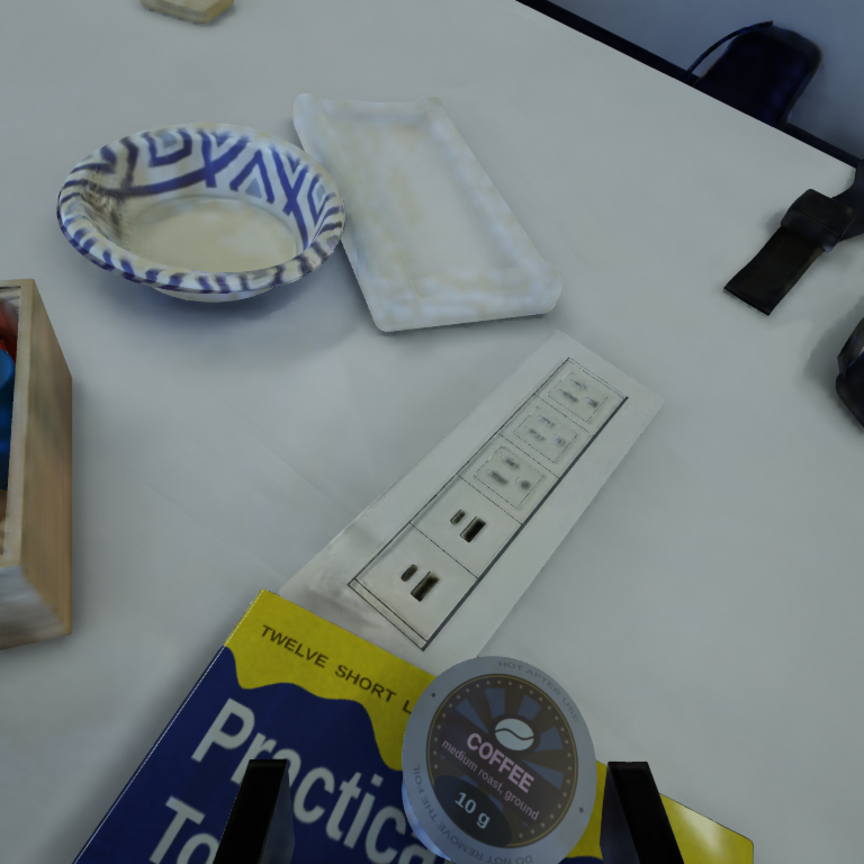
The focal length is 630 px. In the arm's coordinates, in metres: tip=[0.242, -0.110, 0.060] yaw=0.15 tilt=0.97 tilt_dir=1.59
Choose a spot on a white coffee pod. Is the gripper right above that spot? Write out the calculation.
White coffee pod: pixel (471, 746)
Going straight down, the gripper lands at: (417, 797)
Error right in the picture ≈ 0.013 m
Error up in the picture ≈ 0.012 m
Picture right, in the arm's axes = (cos(yaw), sin(yaw)) = (cos(0.15), sin(0.15)) = (0.989, 0.149)
Picture up, in the arm's axes = (-sin(yaw), cos(yaw)) = (-0.149, 0.989)
Move = error right * picture right + error up * picture up = 0.013 * (0.989, 0.149) + 0.012 * (-0.149, 0.989) = (0.011, 0.014) m
Target = tip + move = (0.242, -0.110) + (0.011, 0.014) = (0.253, -0.096) m
Length of the move = sqrt(0.011^2 + 0.014^2) = 0.018 m
Lined up (within 0.02 m)? 0.018 < 0.02, so yes
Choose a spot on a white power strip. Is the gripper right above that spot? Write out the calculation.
White power strip: pixel (559, 432)
Going straight down, the gripper lands at: (417, 797)
Error right in the picture ≈ 0.090 m
Error up in the picture ≈ 0.188 m
Picture right, in the arm's axes = (cos(yaw), sin(yaw)) = (cos(0.15), sin(0.15)) = (0.989, 0.149)
Picture up, in the arm's axes = (-sin(yaw), cos(yaw)) = (-0.149, 0.989)
Move = error right * picture right + error up * picture up = 0.090 * (0.989, 0.149) + 0.188 * (-0.149, 0.989) = (0.061, 0.199) m
Target = tip + move = (0.242, -0.110) + (0.061, 0.199) = (0.303, 0.089) m
Length of the move = sqrt(0.061^2 + 0.199^2) = 0.208 m
Lined up (within 0.02 m)? 0.208 >= 0.02, so no
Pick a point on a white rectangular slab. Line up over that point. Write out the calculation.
White rectangular slab: pixel (453, 222)
Going straight down, the gripper lands at: (417, 797)
Error right in the picture ≈ 0.030 m
Error up in the picture ≈ 0.339 m
Picture right, in the arm's axes = (cos(yaw), sin(yaw)) = (cos(0.15), sin(0.15)) = (0.989, 0.149)
Picture up, in the arm's axes = (-sin(yaw), cos(yaw)) = (-0.149, 0.989)
Move = error right * picture right + error up * picture up = 0.030 * (0.989, 0.149) + 0.339 * (-0.149, 0.989) = (-0.021, 0.340) m
Target = tip + move = (0.242, -0.110) + (-0.021, 0.340) = (0.221, 0.230) m
Length of the move = sqrt((-0.021)^2 + 0.340^2) = 0.341 m
Lined up already (within 0.02 m)? 0.341 >= 0.02, so no
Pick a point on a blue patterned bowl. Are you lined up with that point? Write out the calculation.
Blue patterned bowl: pixel (156, 225)
Going straight down, the gripper lands at: (417, 797)
Error right in the picture ≈ -0.152 m
Error up in the picture ≈ 0.309 m
Picture right, in the arm's axes = (cos(yaw), sin(yaw)) = (cos(0.15), sin(0.15)) = (0.989, 0.149)
Picture up, in the arm's axes = (-sin(yaw), cos(yaw)) = (-0.149, 0.989)
Move = error right * picture right + error up * picture up = -0.152 * (0.989, 0.149) + 0.309 * (-0.149, 0.989) = (-0.196, 0.283) m
Target = tip + move = (0.242, -0.110) + (-0.196, 0.283) = (0.046, 0.173) m
Length of the move = sqrt((-0.196)^2 + 0.283^2) = 0.344 m
Lined up (within 0.02 m)? 0.344 >= 0.02, so no
